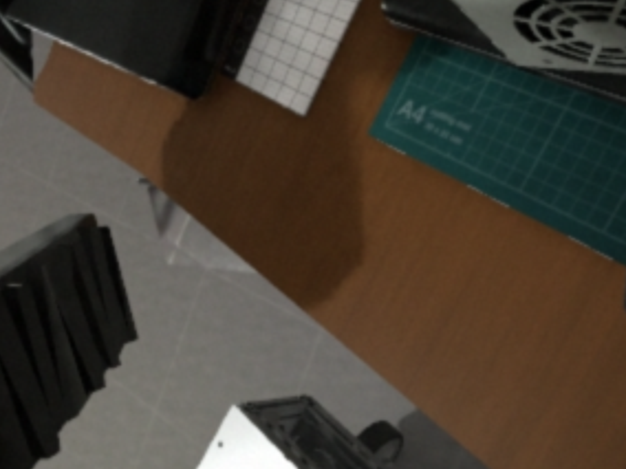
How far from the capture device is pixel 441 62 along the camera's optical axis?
33.8cm

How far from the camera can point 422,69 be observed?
1.134ft

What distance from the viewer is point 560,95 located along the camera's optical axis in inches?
11.35

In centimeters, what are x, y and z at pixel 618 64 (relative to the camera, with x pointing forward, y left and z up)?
(24.5, -14.3, 7.9)

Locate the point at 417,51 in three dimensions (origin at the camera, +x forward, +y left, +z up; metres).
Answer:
(0.350, -0.068, 0.112)

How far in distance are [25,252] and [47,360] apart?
0.044 ft

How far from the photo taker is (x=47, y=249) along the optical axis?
0.249 feet

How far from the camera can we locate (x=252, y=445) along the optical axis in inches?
31.15

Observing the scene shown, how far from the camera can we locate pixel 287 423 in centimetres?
90.2

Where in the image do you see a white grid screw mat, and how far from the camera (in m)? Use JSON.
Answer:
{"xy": [289, 42], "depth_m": 0.418}

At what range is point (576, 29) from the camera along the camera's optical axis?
219mm

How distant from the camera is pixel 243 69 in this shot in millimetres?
443
